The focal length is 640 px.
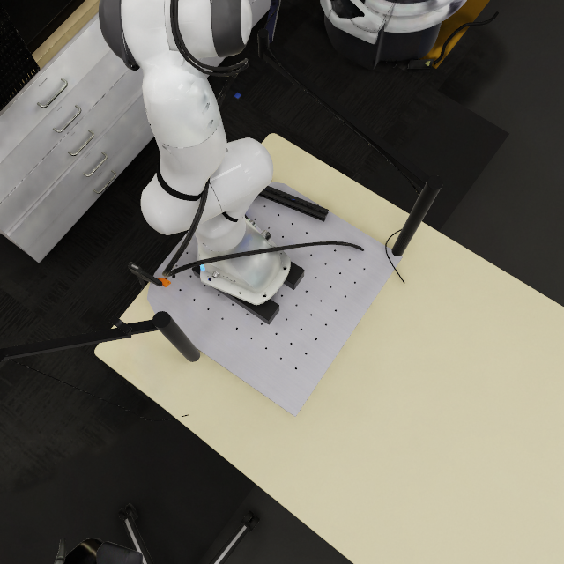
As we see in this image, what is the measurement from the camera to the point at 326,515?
137.7cm

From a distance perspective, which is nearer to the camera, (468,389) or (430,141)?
(468,389)

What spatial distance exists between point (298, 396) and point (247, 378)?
0.124 m

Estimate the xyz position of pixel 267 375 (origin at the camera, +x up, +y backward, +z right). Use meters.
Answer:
(-0.216, -1.460, -0.033)

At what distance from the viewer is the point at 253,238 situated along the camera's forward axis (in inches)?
54.58

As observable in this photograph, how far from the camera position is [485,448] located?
1.416 metres

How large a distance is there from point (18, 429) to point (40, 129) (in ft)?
3.510

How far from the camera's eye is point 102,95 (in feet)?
6.773

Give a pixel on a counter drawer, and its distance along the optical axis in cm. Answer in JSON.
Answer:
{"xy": [31, 195], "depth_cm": 206.2}

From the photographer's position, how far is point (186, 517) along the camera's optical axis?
2169 millimetres

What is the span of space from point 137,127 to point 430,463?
1.601 metres

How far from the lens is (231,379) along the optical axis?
1.470m

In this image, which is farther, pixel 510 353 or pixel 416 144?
pixel 416 144

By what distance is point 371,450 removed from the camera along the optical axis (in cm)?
141.7

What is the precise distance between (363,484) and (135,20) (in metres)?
1.031

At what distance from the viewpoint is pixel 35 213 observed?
2129mm

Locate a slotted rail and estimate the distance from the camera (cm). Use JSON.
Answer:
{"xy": [300, 204], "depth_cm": 157.1}

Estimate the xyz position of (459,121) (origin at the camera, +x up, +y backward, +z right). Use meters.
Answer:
(0.666, -2.630, 0.735)

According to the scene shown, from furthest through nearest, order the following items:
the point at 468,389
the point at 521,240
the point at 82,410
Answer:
the point at 521,240 > the point at 82,410 > the point at 468,389
